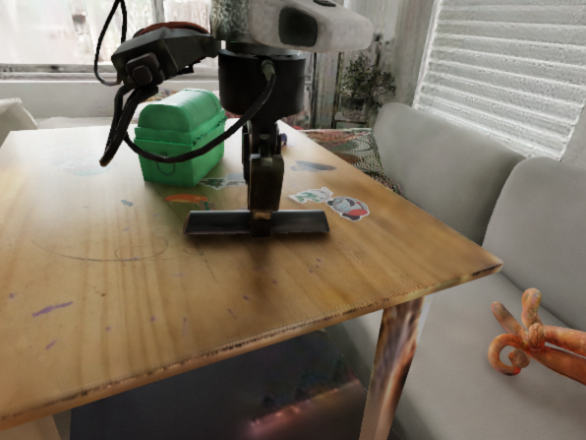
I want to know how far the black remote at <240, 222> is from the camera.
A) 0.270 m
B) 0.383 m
B)
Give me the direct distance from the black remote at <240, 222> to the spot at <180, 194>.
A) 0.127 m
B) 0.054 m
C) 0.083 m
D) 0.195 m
A)
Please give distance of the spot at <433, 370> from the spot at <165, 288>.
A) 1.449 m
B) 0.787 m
B)
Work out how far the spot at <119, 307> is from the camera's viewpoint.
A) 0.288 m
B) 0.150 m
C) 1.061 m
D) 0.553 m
A)
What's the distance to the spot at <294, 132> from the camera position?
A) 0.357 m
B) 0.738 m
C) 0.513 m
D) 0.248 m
B)
